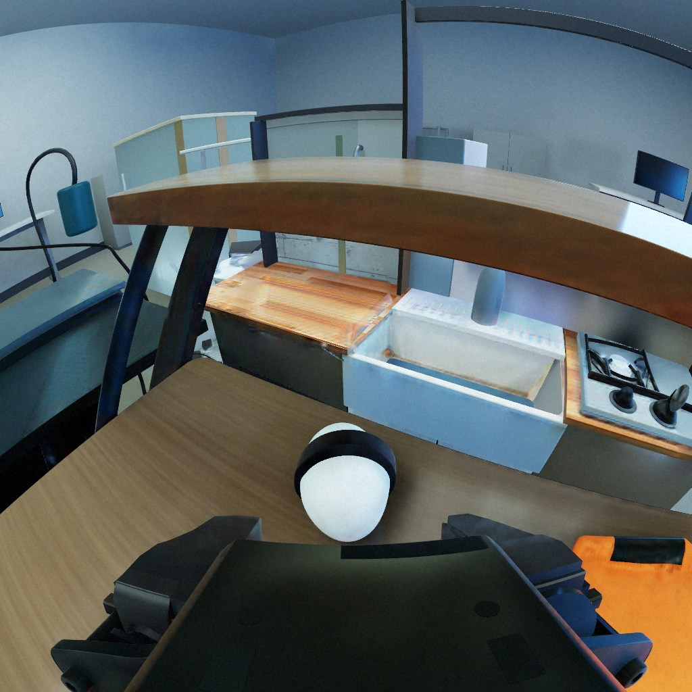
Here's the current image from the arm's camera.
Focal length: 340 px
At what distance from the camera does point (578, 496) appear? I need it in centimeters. That's 13.0 cm.
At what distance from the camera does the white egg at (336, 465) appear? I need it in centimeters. That's 11.5 cm.
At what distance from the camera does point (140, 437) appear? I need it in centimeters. That's 16.8 cm.
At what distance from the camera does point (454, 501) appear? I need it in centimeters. That's 13.8 cm.
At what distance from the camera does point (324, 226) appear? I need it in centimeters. That's 8.2 cm.
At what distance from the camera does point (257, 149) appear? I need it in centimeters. That's 64.8 cm.
